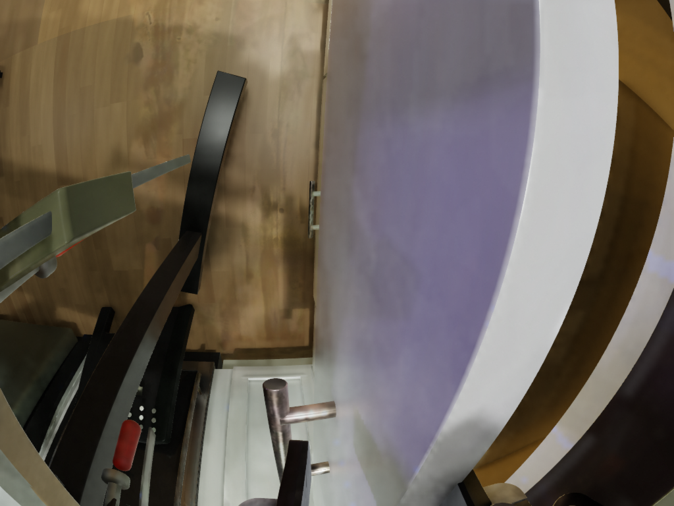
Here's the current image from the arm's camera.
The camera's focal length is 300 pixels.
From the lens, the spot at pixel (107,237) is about 83.1 centimeters away.
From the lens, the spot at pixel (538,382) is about 27.9 centimeters away.
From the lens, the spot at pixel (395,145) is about 6.6 centimeters away.
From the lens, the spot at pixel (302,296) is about 105.8 centimeters away.
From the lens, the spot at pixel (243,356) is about 112.0 centimeters away.
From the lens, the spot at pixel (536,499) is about 7.5 centimeters away.
